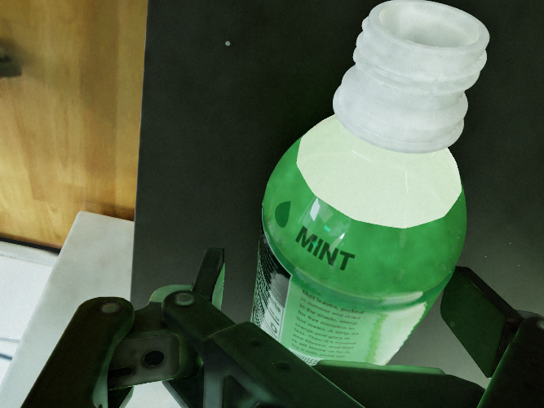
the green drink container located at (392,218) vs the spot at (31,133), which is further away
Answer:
the spot at (31,133)
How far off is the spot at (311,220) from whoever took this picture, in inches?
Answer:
about 4.3 in
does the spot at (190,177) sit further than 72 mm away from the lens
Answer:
yes
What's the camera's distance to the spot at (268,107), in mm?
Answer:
about 144 mm
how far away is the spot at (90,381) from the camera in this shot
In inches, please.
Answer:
about 3.1 in
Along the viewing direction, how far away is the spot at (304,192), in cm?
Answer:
about 11.0 cm
